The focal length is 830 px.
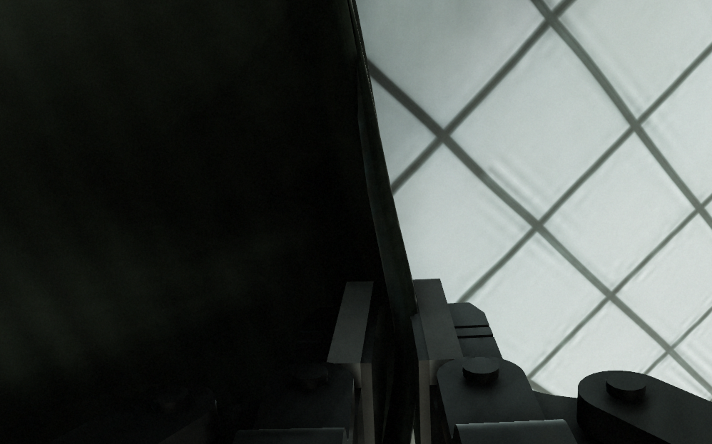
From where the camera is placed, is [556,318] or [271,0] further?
[556,318]

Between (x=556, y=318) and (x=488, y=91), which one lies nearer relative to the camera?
(x=488, y=91)

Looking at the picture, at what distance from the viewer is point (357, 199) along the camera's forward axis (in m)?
0.16

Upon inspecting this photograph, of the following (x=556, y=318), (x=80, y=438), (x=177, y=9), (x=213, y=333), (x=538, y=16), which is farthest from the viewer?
(x=556, y=318)

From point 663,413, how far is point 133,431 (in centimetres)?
6.5

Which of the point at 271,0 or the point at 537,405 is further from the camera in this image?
the point at 271,0

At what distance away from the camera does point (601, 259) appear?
0.25 meters

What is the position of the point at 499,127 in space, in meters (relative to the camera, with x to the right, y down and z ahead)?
(0.036, -0.024, 0.208)

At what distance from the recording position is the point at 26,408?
0.15 m

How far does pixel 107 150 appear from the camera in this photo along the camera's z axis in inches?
5.24

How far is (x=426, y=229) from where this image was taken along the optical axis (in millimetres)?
216

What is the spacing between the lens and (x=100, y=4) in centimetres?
12.0

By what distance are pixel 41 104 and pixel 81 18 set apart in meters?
0.01

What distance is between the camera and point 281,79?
0.14 meters

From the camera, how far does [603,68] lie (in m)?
0.21

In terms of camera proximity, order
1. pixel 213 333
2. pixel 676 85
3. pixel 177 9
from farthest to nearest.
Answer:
1. pixel 676 85
2. pixel 213 333
3. pixel 177 9

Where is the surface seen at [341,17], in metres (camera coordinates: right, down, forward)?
(-0.002, -0.032, 0.128)

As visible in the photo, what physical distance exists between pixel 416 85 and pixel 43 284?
0.307 feet

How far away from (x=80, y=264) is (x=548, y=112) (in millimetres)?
124

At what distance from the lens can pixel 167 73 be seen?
0.13 m

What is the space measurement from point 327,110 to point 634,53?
106 mm

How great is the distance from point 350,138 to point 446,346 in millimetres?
42

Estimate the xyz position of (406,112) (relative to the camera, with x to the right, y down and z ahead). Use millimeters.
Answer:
(12, -26, 194)
